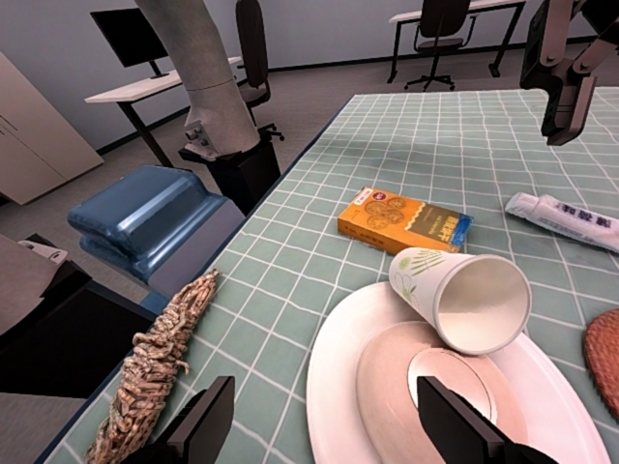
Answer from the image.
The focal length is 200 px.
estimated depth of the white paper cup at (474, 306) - 17.7 cm
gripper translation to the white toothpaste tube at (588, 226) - 31.9 cm right; 10.1 cm up; 12.6 cm forward
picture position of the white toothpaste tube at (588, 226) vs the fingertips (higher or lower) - Higher
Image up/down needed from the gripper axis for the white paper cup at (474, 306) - Up
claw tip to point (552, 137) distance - 23.2 cm
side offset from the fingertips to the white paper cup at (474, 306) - 13.6 cm right
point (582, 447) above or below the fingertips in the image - Below
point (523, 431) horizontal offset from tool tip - 12.3 cm right
